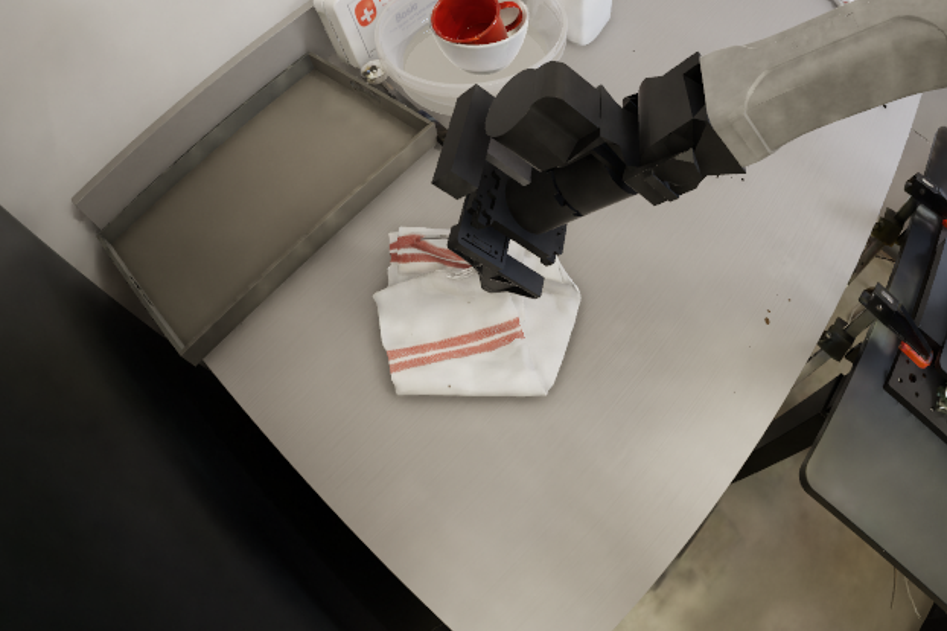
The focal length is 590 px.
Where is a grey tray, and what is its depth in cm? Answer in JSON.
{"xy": [223, 270], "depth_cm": 71.2}
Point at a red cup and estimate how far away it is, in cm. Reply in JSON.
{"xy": [463, 23], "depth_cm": 75.4}
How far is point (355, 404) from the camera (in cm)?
60.4
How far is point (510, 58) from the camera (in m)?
0.713
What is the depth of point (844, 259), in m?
0.553
